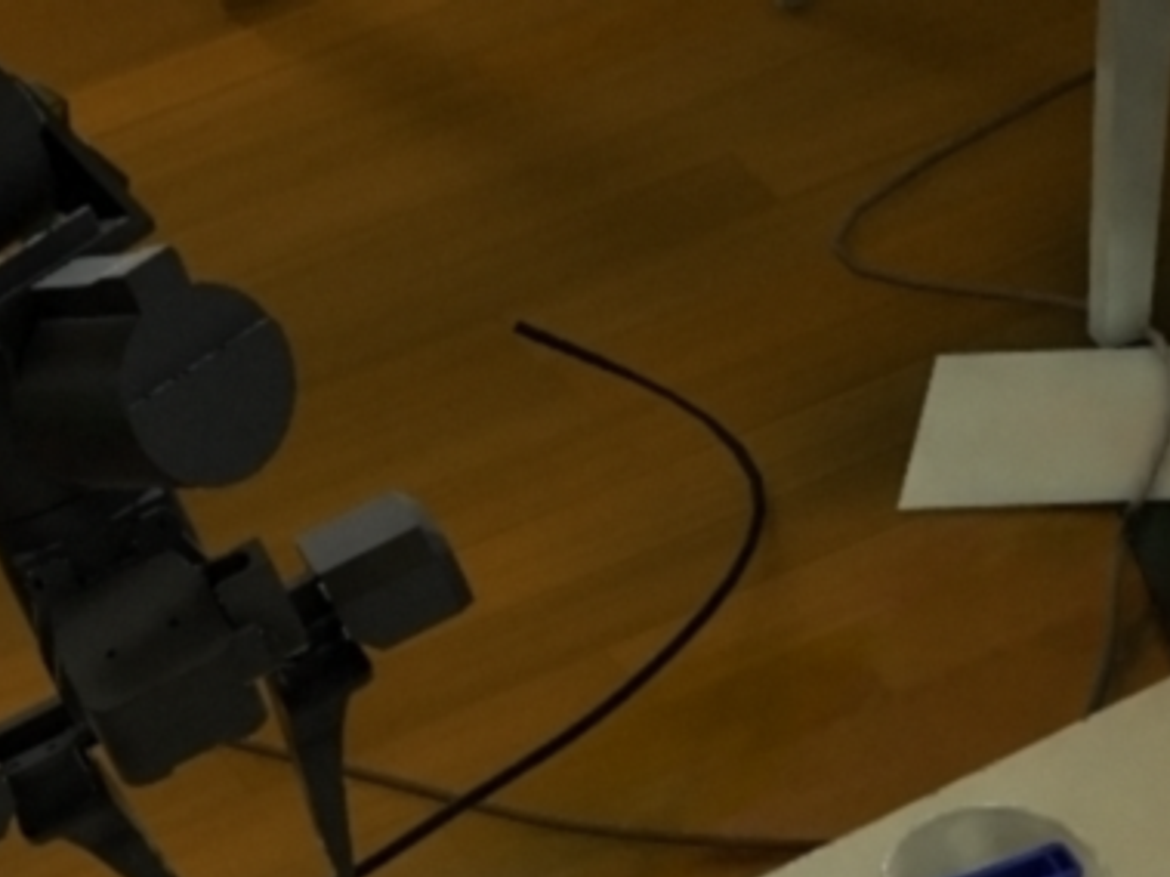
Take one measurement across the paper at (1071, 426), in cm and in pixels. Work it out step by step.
Real size ~ 14.4 cm
Opposite edges: (917, 432), (1160, 423)
Size in pixels = sqrt((1160 - 917)**2 + (432 - 423)**2) = 243 px
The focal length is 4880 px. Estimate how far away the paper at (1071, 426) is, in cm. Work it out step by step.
Depth = focal length * real size / size in pixels = 4880 * 14.4 / 243 = 289.2 cm
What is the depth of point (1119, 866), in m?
1.87
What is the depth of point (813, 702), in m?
2.80
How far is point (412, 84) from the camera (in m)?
3.20
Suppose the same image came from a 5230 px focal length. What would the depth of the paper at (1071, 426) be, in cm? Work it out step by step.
Depth = focal length * real size / size in pixels = 5230 * 14.4 / 243 = 309.9 cm
